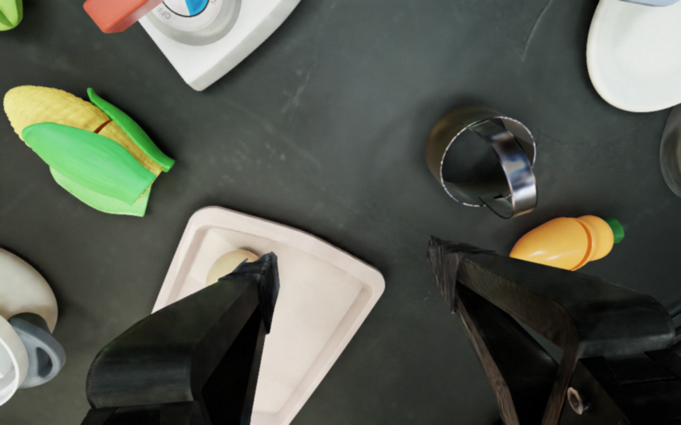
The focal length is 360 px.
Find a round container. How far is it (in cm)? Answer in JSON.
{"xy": [489, 190], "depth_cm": 23.6}
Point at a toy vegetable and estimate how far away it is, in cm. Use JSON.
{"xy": [110, 164], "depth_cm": 18.7}
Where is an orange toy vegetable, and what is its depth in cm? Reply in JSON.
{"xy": [596, 244], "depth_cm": 24.7}
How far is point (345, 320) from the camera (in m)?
0.298
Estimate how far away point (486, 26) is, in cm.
20.8
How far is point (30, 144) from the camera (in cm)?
17.5
